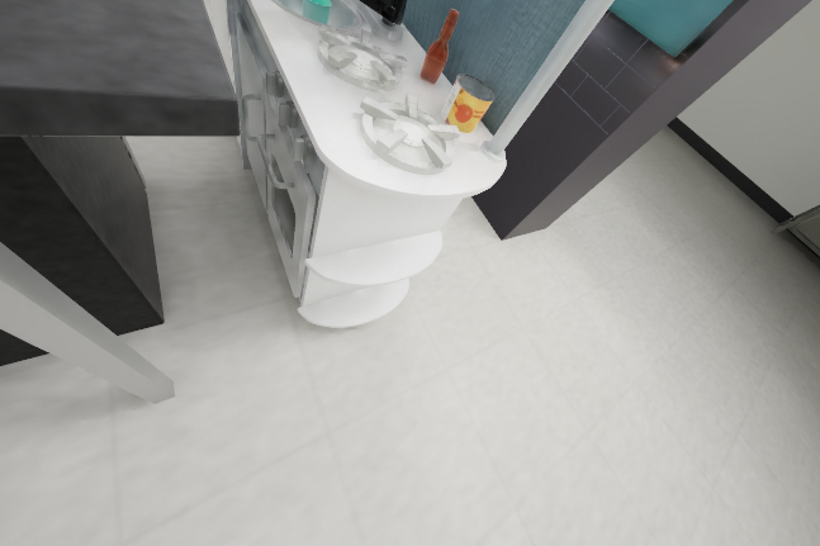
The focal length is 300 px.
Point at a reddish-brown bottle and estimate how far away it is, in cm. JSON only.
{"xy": [430, 69], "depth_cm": 48.7}
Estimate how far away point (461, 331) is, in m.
0.839
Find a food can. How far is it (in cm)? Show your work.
Location: (468, 110)
Endpoints: (449, 93), (483, 114)
Size in pixels = √((483 − 449)² + (114 − 93)²) = 40 px
Actual size ≈ 5.8 cm
Distance = focal length × actual size ÷ size in pixels = 300 × 5.8 ÷ 40 = 43.5 cm
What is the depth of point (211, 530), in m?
0.470
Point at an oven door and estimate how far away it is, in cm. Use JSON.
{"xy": [293, 176], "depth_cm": 44.5}
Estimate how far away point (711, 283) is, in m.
1.554
